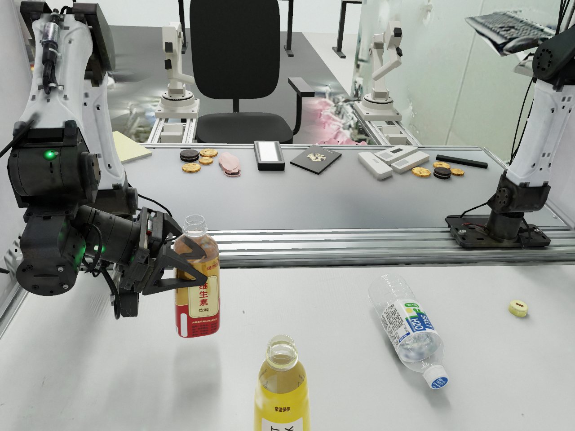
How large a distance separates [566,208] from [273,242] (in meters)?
0.69

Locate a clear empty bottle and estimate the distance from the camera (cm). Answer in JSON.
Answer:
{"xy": [396, 307], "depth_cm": 70.1}

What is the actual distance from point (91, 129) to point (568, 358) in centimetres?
84.0

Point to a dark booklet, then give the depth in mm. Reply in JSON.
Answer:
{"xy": [309, 160], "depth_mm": 1255}

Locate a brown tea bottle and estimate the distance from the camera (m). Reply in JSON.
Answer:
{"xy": [191, 309], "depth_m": 0.612}

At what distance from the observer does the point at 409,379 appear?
666mm

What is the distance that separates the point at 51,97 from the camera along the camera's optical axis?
1.676 feet

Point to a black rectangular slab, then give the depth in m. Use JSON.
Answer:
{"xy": [269, 159], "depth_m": 1.211}

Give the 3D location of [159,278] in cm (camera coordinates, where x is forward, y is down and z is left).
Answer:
(55.4, 7.8, 15.8)

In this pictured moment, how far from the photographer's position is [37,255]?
452 millimetres

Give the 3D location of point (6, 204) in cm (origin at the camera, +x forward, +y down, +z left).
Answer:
(83.0, -2.0, 51.9)

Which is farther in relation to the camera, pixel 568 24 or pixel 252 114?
pixel 252 114

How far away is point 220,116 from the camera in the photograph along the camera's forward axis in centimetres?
241.1

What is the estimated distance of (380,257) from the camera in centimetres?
93.0

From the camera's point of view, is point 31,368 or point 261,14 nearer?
point 31,368

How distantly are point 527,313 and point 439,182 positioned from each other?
479mm

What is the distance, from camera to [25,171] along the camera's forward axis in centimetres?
47.1

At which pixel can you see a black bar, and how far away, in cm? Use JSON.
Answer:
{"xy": [482, 165], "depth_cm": 128.3}

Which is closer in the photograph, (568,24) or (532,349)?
(532,349)

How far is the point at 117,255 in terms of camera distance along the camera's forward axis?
54.7 cm

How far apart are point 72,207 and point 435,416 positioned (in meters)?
0.54

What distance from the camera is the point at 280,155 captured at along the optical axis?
123.7cm

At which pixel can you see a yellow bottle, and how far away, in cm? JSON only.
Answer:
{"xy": [273, 404], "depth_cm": 44.2}
